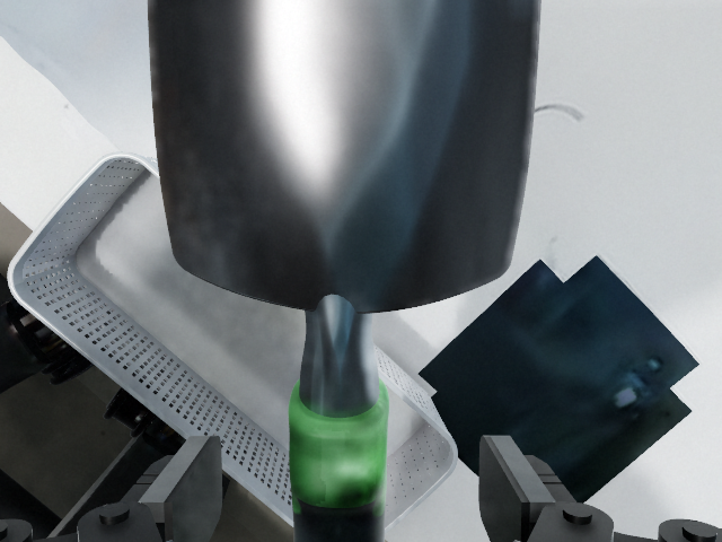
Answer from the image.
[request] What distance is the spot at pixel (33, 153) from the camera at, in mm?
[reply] I'd say 334 millimeters.
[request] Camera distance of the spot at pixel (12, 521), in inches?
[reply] Depth: 4.0 inches.
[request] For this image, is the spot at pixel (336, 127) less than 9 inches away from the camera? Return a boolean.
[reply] True
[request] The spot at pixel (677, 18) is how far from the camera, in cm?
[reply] 32.4 centimeters, roughly.
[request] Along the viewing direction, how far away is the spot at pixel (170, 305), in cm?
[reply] Maybe 35.2 centimeters.
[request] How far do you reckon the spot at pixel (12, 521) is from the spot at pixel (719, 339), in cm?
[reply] Straight line: 39.2 centimeters.
